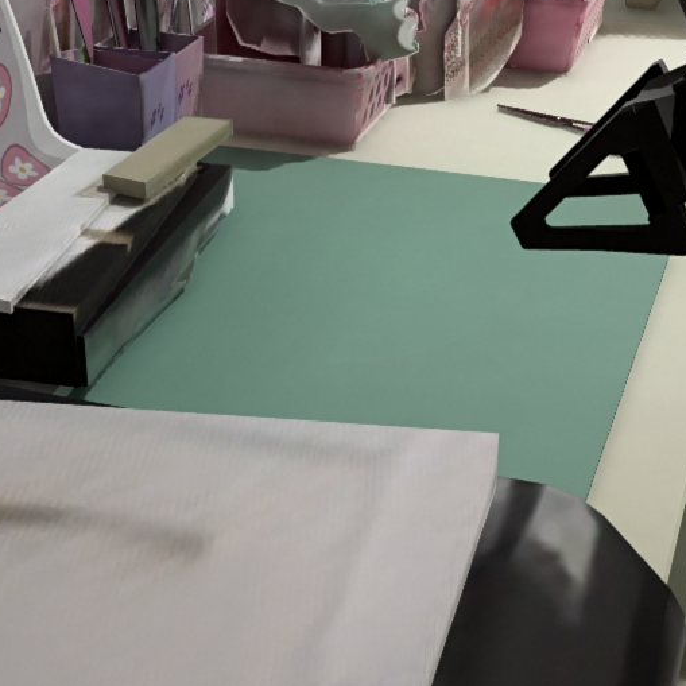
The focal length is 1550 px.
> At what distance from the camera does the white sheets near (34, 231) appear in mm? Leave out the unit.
929
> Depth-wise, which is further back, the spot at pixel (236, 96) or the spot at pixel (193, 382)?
spot at pixel (236, 96)
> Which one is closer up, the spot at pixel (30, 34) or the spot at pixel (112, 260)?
spot at pixel (112, 260)
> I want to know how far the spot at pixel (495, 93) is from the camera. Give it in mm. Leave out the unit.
1346
